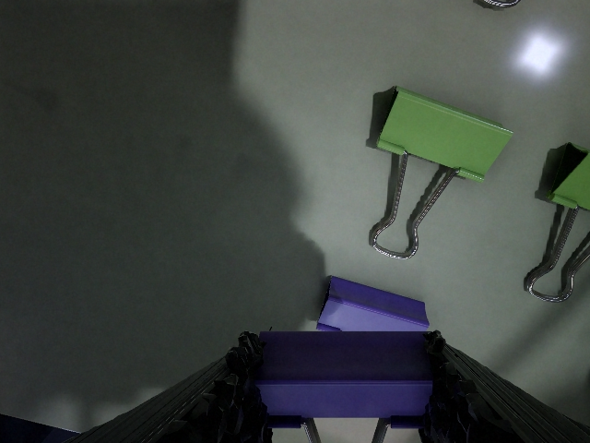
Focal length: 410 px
Input: Is the green clip located at (484, 138) inside 16 centimeters of the manipulator's finger tips?
Output: yep
